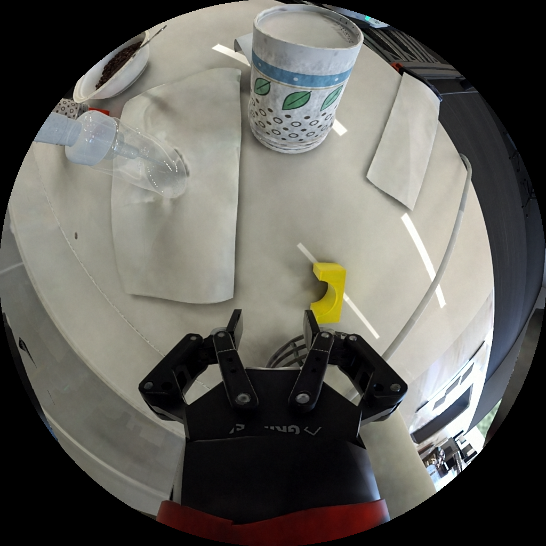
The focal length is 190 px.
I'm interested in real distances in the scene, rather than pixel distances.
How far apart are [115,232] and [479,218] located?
588mm

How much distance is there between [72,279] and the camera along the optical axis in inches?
7.09

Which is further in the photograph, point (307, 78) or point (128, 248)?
point (128, 248)

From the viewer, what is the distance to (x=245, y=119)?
162mm

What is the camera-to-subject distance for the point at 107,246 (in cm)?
20.3

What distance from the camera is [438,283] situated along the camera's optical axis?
0.416 ft

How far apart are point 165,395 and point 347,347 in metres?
0.110

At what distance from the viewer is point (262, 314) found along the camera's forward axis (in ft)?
0.759

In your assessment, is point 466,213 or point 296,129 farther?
point 466,213

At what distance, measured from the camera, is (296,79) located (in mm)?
66

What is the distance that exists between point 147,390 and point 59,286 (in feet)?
0.913

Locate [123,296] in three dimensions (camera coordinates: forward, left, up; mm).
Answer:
(226, 230, -37)

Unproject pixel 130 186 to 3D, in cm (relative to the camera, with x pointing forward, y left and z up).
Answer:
(17.1, 17.8, 10.8)

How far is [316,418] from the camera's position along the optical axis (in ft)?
0.204

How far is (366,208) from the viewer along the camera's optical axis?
0.193 m

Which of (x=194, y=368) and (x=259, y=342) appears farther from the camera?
(x=259, y=342)

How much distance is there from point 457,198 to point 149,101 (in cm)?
46.6
